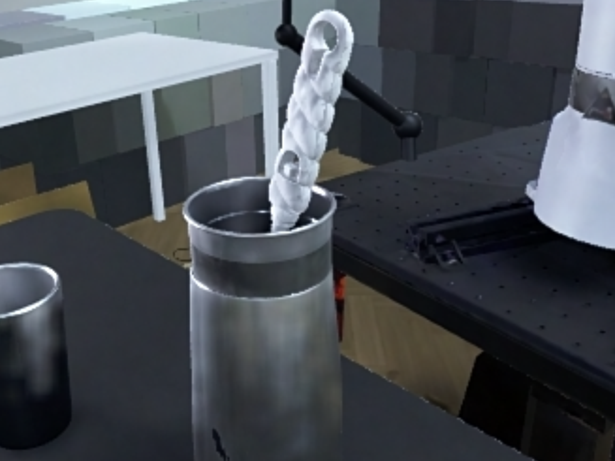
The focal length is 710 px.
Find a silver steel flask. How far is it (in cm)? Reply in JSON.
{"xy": [281, 298], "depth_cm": 36.0}
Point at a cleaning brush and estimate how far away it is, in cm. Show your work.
Location: (309, 108)
Endpoints: (281, 231), (336, 11)
Span in pixels = √((336 − 281)² + (231 − 11)²) = 227 px
True span ≈ 10.9 cm
Distance from the camera = focal length × true span ÷ span in pixels = 710 × 10.9 ÷ 227 = 34.1 cm
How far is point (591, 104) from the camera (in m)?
0.584
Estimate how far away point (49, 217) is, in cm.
98.4
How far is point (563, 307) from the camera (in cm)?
59.1
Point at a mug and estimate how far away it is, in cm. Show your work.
Location: (2, 330)
Endpoints: (1, 265), (16, 449)
Span in pixels = √((16 − 1)² + (449 − 265)²) = 185 px
True span ≈ 14.3 cm
Distance from the camera = focal length × true span ÷ span in pixels = 710 × 14.3 ÷ 185 = 54.9 cm
